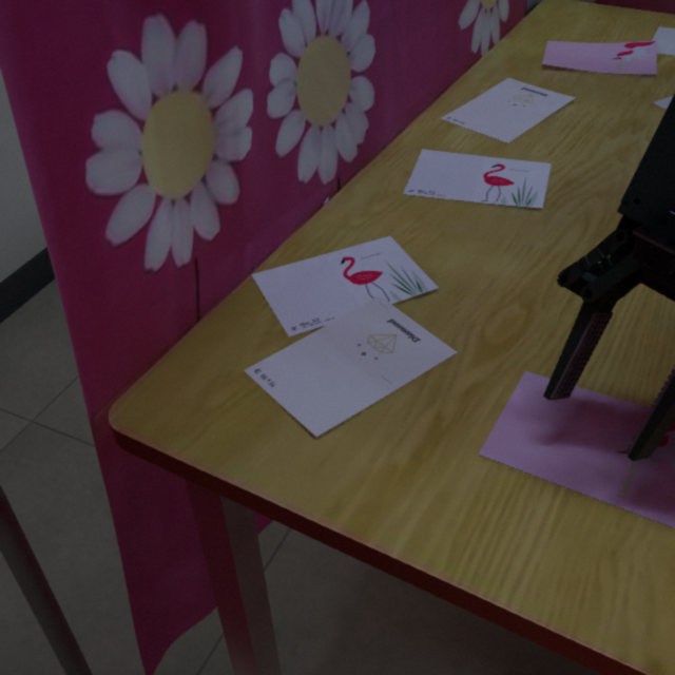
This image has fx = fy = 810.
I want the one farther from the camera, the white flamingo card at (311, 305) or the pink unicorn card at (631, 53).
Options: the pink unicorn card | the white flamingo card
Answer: the pink unicorn card
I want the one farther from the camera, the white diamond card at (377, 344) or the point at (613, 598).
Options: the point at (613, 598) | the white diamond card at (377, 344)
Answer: the white diamond card at (377, 344)
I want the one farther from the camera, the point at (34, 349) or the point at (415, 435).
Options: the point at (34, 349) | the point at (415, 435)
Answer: the point at (34, 349)
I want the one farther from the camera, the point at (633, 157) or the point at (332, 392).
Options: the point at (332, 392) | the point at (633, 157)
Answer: the point at (633, 157)
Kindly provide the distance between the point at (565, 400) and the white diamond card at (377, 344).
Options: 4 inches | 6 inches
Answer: 6 inches
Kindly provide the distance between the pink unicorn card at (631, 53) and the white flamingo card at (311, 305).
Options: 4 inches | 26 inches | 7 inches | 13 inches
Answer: 26 inches
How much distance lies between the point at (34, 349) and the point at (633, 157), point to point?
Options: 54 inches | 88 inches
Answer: 54 inches
